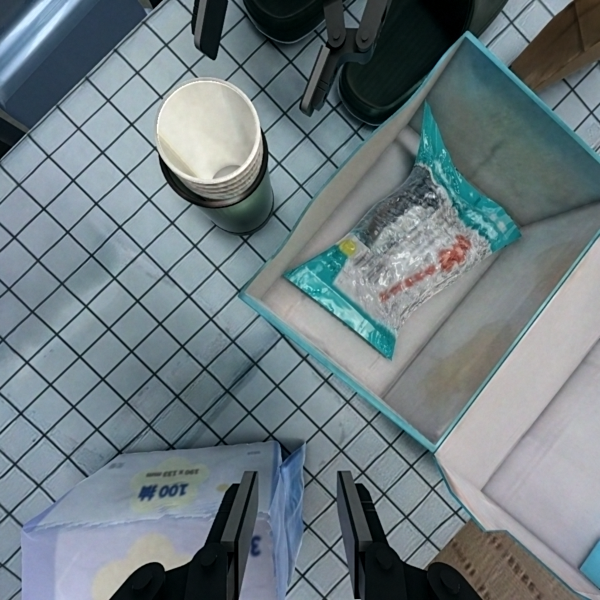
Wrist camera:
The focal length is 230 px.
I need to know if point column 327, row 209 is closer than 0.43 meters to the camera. yep
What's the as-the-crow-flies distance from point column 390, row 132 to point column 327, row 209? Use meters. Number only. 0.084
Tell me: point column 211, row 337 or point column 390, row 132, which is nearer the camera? point column 390, row 132
